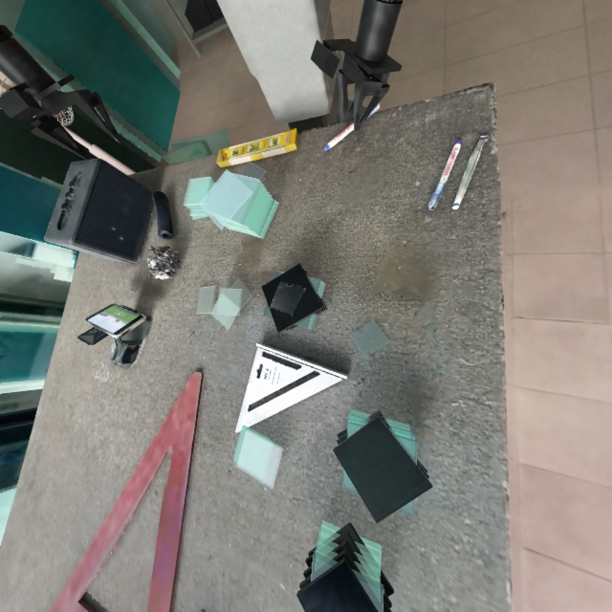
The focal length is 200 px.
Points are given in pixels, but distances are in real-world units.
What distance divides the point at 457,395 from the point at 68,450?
102.4 centimetres

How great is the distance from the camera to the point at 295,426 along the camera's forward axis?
380mm

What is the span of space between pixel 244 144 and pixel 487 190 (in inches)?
22.00

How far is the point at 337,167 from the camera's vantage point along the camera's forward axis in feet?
1.440

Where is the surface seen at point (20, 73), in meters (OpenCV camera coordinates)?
(-0.490, -0.400, 0.338)

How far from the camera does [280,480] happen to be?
0.373 metres

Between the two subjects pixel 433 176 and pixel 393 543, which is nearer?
pixel 393 543

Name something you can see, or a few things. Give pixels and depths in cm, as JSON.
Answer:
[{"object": "black curved cylinder", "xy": [163, 206], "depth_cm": 57.1}, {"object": "translucent green square", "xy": [377, 593], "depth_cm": 25.2}, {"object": "black speaker", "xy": [107, 219], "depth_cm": 52.6}, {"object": "phone", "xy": [121, 319], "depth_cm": 50.1}]

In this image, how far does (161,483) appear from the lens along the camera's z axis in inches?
18.10

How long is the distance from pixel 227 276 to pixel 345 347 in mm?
334

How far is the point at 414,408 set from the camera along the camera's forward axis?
0.322m

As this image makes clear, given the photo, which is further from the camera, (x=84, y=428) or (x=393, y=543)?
(x=84, y=428)

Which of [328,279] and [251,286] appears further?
[251,286]

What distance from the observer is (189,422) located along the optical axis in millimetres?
453

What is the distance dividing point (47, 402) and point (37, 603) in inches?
20.30

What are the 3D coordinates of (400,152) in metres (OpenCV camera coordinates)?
(0.190, -0.310, 0.397)

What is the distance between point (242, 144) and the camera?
524mm

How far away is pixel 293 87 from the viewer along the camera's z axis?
49.1 centimetres
